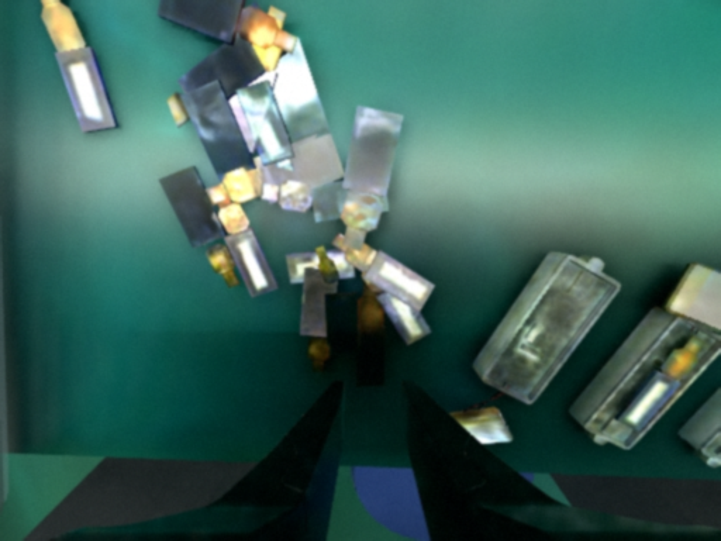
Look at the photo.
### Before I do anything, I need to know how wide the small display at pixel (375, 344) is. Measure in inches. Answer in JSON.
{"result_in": 0.5}

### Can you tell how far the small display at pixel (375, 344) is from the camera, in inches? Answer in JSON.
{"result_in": 4.7}

